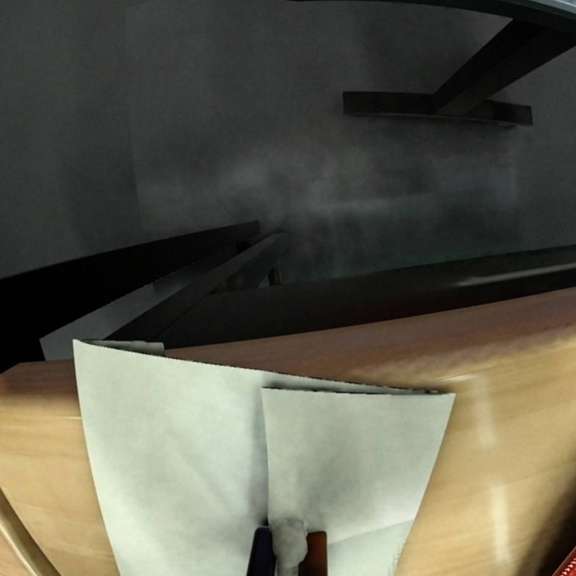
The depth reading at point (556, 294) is 110mm.
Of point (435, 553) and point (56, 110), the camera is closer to point (435, 553).
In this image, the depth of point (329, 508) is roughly 85mm.
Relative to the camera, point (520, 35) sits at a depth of 391mm.
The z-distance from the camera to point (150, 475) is 89mm.
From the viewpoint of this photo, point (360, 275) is 256mm away.
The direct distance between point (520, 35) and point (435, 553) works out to 624mm.
